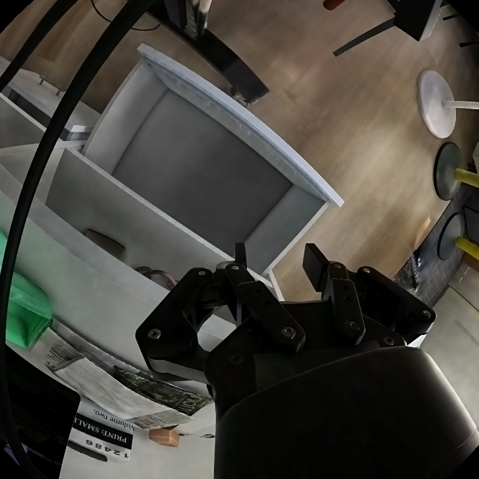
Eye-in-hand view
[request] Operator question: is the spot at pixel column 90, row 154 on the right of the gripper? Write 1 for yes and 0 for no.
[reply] 0
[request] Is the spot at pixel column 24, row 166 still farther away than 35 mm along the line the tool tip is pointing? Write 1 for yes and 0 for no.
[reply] 1
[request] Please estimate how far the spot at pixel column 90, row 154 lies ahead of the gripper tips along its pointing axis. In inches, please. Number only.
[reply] 10
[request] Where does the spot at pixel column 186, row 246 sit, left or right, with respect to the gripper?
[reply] left
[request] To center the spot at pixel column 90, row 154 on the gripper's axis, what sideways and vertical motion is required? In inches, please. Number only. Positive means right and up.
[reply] (-14, 4)
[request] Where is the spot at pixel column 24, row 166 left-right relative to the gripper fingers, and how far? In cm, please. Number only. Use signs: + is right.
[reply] -36
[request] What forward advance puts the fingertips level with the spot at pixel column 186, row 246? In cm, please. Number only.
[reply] 21
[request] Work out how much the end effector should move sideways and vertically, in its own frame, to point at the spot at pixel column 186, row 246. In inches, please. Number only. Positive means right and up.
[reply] (-5, -3)
